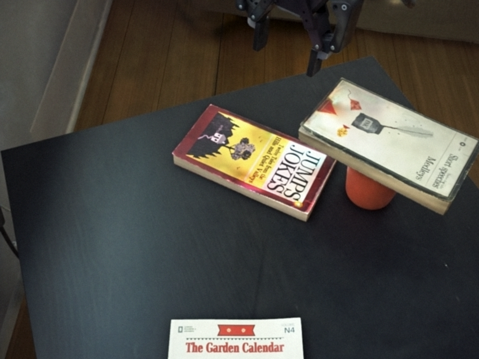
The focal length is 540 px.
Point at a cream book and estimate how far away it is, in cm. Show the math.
Location: (429, 145)
Opposite edges: (319, 103), (463, 179)
Span in pixels = sqrt((463 - 319)**2 + (179 - 103)**2) = 163 px
True span ~ 17.6 cm
Depth = focal length * true span / span in pixels = 540 * 17.6 / 163 = 58.3 cm
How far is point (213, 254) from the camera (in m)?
0.614
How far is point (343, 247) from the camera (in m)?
0.625
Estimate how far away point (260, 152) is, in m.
0.688
